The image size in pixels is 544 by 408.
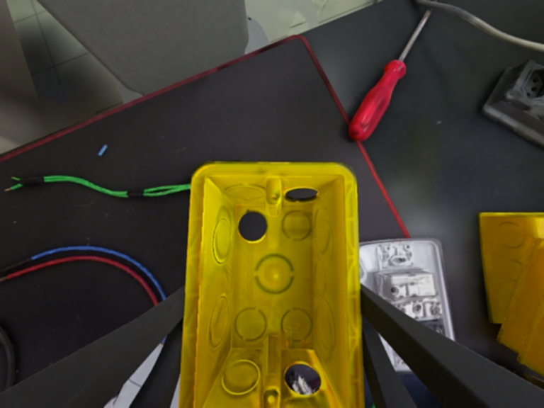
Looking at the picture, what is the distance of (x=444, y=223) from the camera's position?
0.227 meters

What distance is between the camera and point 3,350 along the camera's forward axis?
0.694ft

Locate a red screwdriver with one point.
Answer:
(372,112)

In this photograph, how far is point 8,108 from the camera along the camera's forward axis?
869 mm

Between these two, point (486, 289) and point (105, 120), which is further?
point (105, 120)

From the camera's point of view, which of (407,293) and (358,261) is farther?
(407,293)

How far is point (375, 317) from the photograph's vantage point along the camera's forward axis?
8.0cm

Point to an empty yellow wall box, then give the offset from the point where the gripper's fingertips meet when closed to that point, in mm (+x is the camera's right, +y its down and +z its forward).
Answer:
(230, 285), offset (-25, 6, 23)

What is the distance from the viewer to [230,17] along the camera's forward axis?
260 millimetres

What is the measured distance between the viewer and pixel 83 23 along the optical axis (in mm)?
206

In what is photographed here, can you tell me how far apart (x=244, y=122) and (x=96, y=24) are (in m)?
0.167

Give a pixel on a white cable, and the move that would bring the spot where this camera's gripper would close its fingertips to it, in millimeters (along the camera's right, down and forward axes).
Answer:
(526, 44), offset (237, -192, 94)

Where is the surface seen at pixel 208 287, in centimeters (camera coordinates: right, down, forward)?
(-3.0, 4.0, 10.3)

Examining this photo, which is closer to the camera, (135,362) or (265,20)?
(135,362)

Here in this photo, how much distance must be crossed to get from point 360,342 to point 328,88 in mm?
244

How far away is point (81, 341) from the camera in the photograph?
0.212 metres

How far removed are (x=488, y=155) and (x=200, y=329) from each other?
1.053ft

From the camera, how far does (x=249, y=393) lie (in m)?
0.102

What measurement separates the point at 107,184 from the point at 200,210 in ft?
0.651

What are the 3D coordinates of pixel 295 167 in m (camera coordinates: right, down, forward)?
(0.011, -0.017, 0.099)
